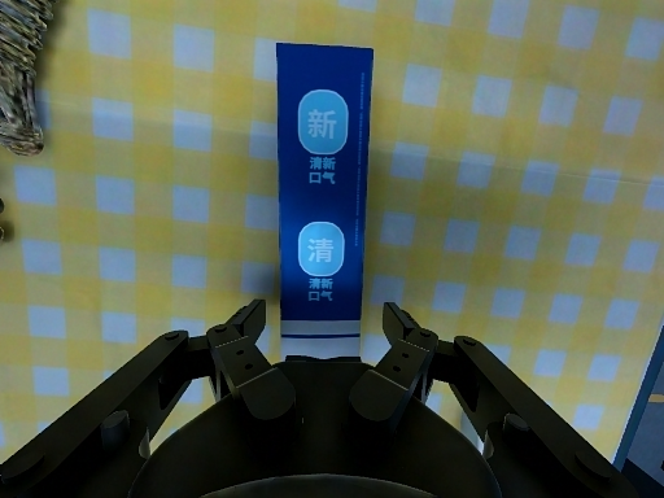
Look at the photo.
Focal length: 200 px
I need to know which of the point at (333, 83) and the point at (507, 308) is farther from the camera.
Answer:
The point at (507, 308)
Looking at this photo, what's the depth of the point at (580, 47)?
Answer:
14.8 centimetres
Is the point at (467, 332) in excess of 37 centimetres from the lens? Reply YES or NO.
Answer:
NO
which one closer to camera, the point at (567, 353) or the point at (223, 26)?
Answer:
The point at (223, 26)
Quick one: depth of the point at (284, 221)?
Answer:
11.7 centimetres
For the log: distance between the point at (333, 83) and the point at (507, 308)?
Answer:
22.4 centimetres
What's the straight distance from the point at (580, 47) over to the point at (467, 332)?
Answer:
24.0 centimetres
